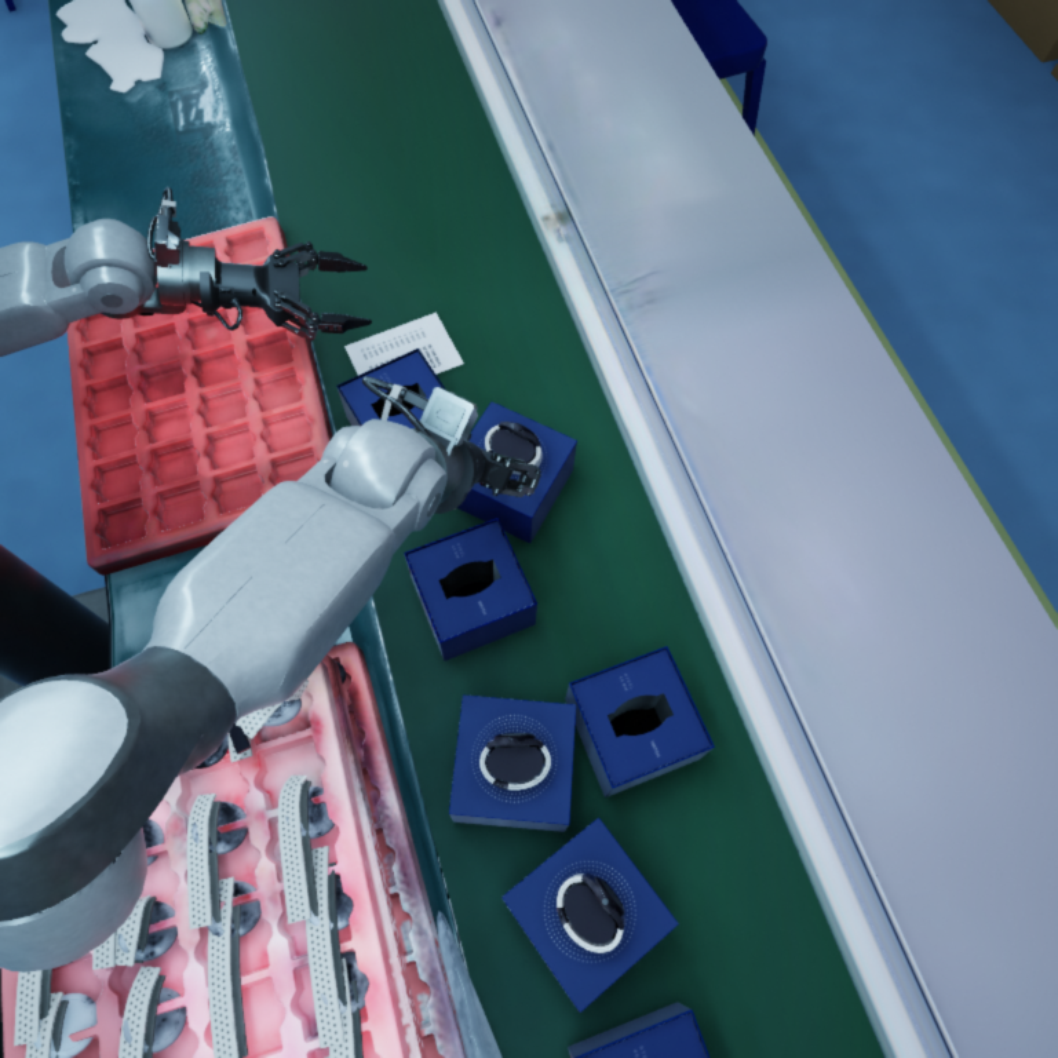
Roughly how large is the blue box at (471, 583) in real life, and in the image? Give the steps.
Physical size ≈ 14.0 cm
Edge pixels: (451, 534), (494, 641)
Size in the image = √((494 - 451)² + (641 - 534)²) = 115 px
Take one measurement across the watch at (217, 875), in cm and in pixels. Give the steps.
Physical size ≈ 10.9 cm
Edge pixels: (217, 800), (217, 922)
Size in the image = 922 - 800 = 122 px
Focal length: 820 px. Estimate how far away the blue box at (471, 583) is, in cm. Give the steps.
Distance from the camera = focal length · physical size / size in the image = 820 · 14.0 / 115 = 99.8 cm
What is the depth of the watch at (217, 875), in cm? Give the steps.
Distance from the camera = focal length · physical size / size in the image = 820 · 10.9 / 122 = 73.3 cm
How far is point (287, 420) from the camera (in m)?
1.12
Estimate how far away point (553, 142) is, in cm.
137.8
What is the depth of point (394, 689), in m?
0.97
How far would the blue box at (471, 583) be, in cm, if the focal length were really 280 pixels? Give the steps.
Distance from the camera = focal length · physical size / size in the image = 280 · 14.0 / 115 = 34.1 cm
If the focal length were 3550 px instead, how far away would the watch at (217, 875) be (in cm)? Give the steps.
Distance from the camera = focal length · physical size / size in the image = 3550 · 10.9 / 122 = 317.2 cm
